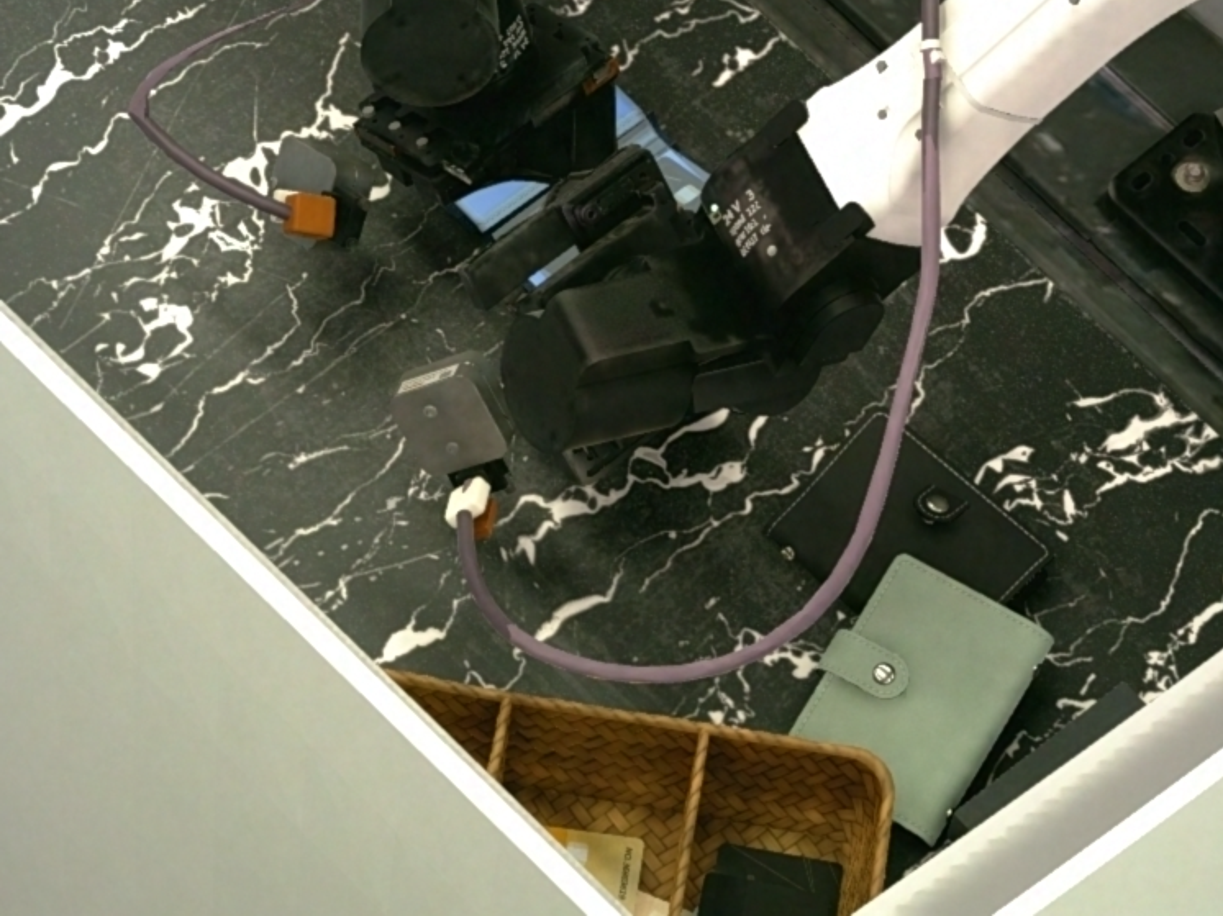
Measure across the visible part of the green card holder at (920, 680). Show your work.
Physical size ~ 8.3 cm
Opposite edges: (830, 644), (994, 741)
Apparent size = sqrt((994 - 830)**2 + (741 - 644)**2) = 191 px
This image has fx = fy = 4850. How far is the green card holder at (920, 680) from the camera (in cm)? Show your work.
Distance = focal length * physical size / apparent size = 4850 * 8.3 / 191 = 210.8 cm
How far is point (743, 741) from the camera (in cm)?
201.9
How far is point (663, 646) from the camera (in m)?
2.108
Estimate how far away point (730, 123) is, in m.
2.252
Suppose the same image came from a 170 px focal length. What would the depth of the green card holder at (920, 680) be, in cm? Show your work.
Distance = focal length * physical size / apparent size = 170 * 8.3 / 191 = 7.4 cm
